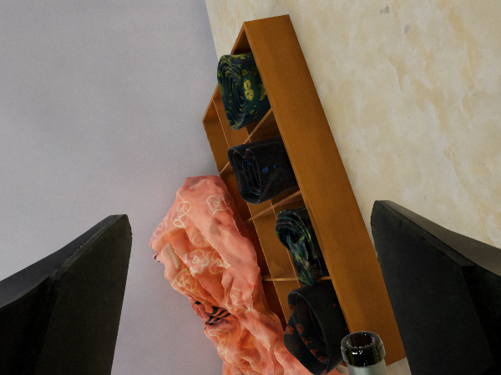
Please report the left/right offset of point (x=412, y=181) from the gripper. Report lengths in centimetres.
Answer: 13.6 to the right
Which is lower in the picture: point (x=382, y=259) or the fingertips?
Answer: Point (x=382, y=259).
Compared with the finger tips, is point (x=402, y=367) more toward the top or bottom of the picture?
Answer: Bottom.
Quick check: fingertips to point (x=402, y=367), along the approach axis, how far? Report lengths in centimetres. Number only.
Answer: 1.5
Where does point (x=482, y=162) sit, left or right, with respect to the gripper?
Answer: right
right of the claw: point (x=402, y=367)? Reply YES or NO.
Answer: YES.
